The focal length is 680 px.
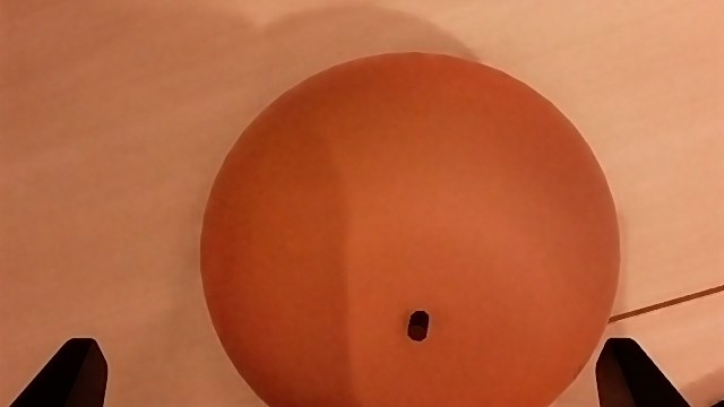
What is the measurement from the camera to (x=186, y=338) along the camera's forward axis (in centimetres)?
17.0

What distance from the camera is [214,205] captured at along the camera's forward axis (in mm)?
108

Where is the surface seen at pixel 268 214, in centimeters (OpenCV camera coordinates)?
(-1.3, 0.2, 9.6)

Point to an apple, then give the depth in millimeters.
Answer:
(319, 299), 95 millimeters

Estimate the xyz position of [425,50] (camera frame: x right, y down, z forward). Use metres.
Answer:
(0.014, -0.033, 0.148)

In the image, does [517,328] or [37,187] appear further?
[37,187]

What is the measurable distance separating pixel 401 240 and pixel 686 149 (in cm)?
9.5

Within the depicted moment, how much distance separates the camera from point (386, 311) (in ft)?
0.32

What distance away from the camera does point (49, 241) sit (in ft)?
0.53

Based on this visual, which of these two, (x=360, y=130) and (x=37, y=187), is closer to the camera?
(x=360, y=130)

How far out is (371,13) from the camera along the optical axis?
0.479 ft

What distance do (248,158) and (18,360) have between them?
0.352ft

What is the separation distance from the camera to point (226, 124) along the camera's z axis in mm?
154

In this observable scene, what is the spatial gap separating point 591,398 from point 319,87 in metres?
0.12

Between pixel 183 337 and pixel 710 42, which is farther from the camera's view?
pixel 183 337

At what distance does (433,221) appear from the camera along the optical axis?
9.1cm

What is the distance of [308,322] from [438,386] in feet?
0.07

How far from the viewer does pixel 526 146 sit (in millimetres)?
95
